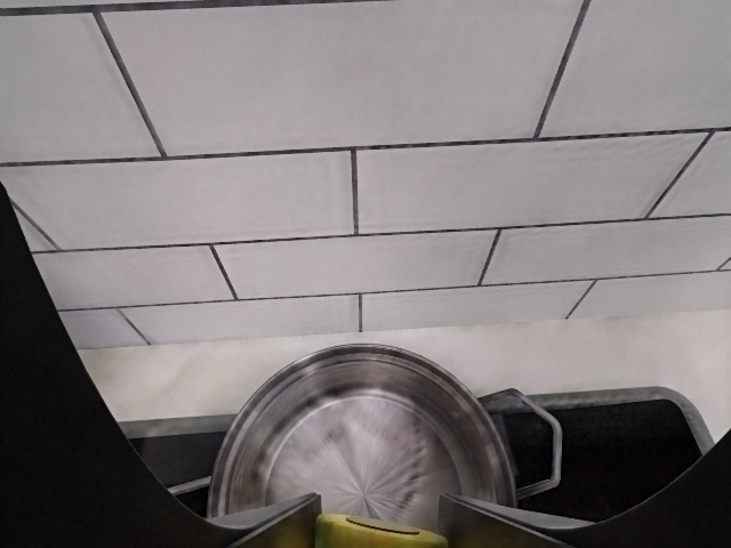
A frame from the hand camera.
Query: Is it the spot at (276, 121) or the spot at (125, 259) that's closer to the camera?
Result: the spot at (276, 121)
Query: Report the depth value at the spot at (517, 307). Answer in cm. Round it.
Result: 20 centimeters
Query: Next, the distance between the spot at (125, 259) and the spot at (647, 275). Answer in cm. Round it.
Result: 20 centimeters
